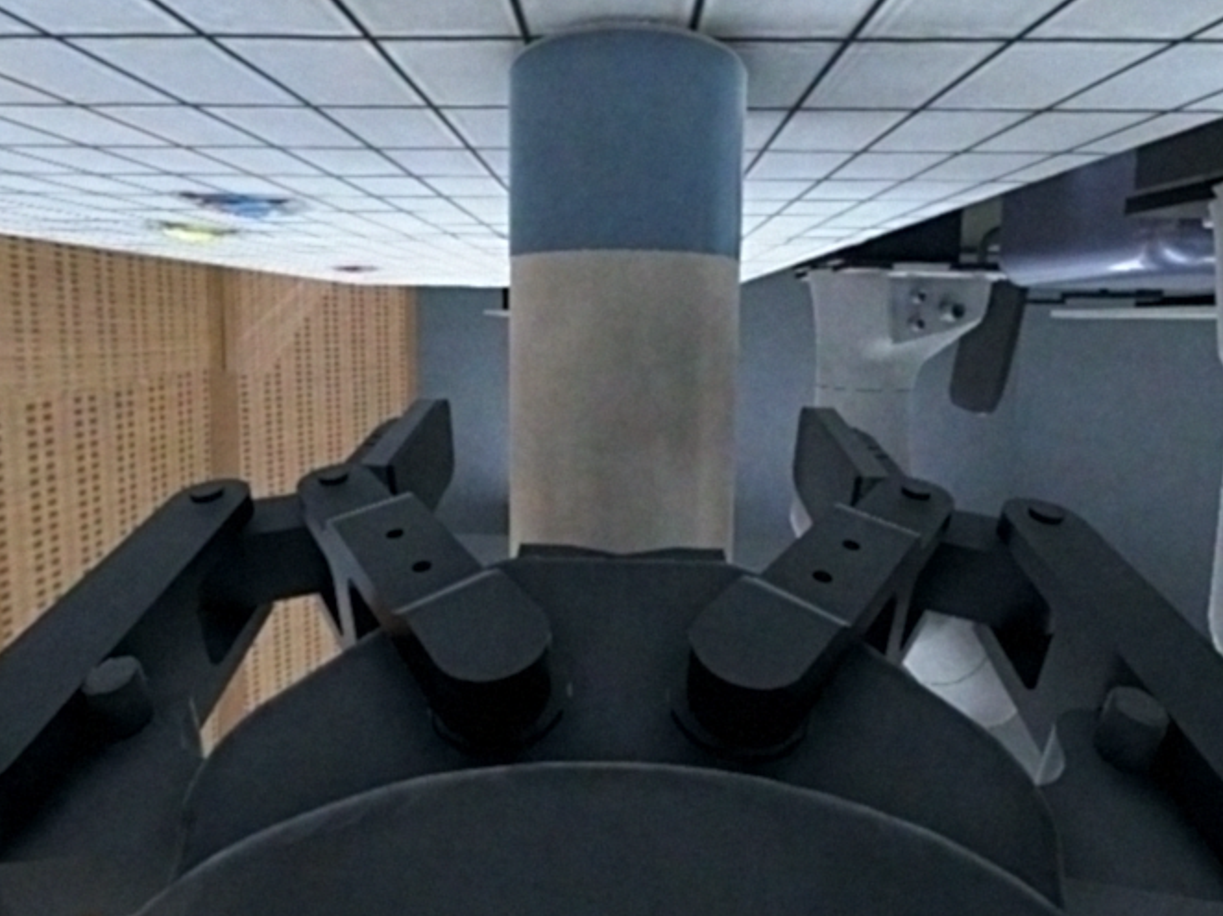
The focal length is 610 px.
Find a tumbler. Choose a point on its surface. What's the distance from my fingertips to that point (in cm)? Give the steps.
Where the fingertips would meet: pixel (624, 430), depth ~ 15.8 cm
Tumbler: pixel (581, 154), depth ~ 13.9 cm
Ahead = object depth - fingertip depth = 13.9 - 15.8 = -1.9 cm
Right of the fingertips ~ -1.0 cm
Down from the fingertips ~ -6.4 cm
Total distance = sqrt(ahead**2 + right**2 + down**2) = sqrt((-1.9)**2 + (-1.0)**2 + (-6.4)**2) = 6.8 cm
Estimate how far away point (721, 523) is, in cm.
15.9
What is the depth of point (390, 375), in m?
1.584
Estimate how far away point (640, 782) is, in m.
0.030
